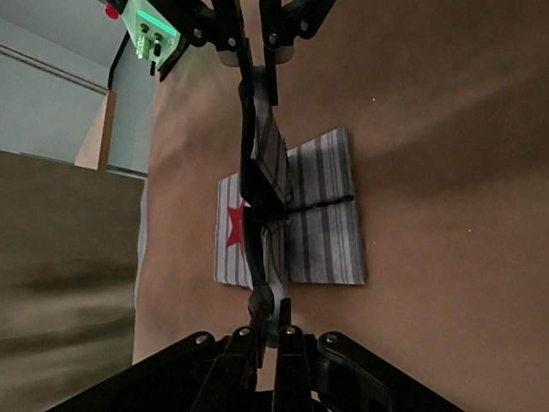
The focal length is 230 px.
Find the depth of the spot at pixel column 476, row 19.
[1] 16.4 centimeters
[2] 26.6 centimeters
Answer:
1
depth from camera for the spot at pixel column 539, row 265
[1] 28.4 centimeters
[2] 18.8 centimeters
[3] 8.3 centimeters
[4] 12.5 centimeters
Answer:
4
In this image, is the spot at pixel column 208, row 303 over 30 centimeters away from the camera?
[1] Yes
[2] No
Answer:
1
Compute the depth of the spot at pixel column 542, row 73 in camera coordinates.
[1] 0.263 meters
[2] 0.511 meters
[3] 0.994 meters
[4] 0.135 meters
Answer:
4
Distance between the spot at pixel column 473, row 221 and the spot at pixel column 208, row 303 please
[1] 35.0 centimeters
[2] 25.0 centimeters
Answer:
1
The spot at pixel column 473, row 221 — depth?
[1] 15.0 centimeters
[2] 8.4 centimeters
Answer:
1
